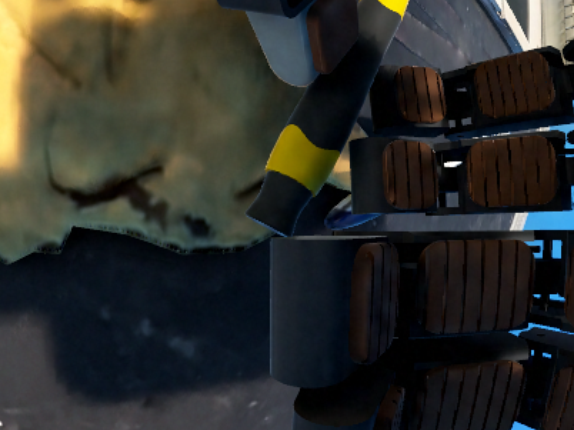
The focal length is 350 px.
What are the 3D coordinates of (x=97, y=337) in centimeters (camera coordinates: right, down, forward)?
(-6.5, 4.2, 10.4)

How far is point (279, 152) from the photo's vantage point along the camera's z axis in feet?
0.274

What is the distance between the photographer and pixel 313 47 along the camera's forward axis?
0.070 meters

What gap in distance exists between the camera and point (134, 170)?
0.288ft

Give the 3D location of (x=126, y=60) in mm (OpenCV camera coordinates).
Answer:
(-39, -38, 74)

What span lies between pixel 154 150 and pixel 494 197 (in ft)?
0.294

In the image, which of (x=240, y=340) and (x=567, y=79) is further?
(x=240, y=340)

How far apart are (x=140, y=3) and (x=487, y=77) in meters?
0.099

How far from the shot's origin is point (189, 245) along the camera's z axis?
0.331 feet

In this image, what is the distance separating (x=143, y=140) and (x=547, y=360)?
117 millimetres

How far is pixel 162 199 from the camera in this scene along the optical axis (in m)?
0.091

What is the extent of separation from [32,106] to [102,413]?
11.2 cm

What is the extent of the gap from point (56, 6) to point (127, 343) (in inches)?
4.25

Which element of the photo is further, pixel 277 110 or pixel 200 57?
pixel 277 110

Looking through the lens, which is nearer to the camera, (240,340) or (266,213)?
(266,213)

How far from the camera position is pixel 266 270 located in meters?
0.138

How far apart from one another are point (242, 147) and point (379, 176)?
0.128 feet

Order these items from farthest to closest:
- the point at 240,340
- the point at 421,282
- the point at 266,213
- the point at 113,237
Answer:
the point at 240,340 > the point at 113,237 > the point at 266,213 > the point at 421,282

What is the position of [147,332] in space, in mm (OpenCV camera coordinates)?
(-49, 42, 114)

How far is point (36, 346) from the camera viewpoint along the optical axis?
0.299 ft

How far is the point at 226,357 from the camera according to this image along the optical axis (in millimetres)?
135

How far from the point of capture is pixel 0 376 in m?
0.084

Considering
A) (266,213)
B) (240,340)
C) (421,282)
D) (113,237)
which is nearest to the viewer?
(421,282)
